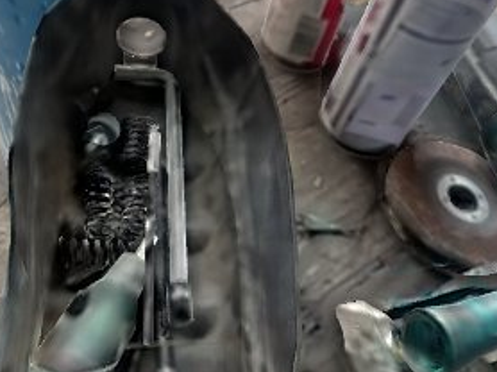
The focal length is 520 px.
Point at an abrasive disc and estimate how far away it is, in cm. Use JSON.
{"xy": [456, 188], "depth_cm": 36.2}
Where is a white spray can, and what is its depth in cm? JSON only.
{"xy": [299, 38], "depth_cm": 37.8}
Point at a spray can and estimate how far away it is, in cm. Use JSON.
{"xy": [415, 54], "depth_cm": 29.6}
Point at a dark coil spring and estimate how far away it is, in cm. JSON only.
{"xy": [108, 213], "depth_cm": 29.9}
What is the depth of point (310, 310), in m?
0.31
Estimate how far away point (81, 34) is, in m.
0.31
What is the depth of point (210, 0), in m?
0.30
